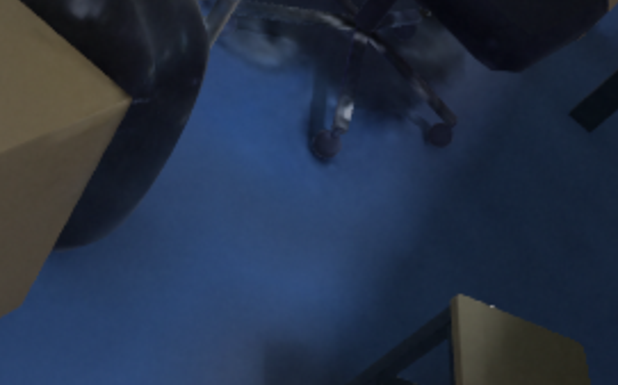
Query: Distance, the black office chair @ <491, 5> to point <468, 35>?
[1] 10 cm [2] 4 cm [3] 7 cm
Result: [3]
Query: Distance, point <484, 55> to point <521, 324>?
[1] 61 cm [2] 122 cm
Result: [1]
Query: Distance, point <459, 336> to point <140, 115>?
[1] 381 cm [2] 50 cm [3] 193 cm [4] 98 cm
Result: [2]
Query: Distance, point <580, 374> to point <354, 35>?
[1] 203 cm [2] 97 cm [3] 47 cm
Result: [2]
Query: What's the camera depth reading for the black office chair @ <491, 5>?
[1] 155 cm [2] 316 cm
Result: [1]
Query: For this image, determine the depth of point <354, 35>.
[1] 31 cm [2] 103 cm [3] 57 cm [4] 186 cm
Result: [4]
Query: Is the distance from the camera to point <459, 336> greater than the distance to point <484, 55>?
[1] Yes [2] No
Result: [2]
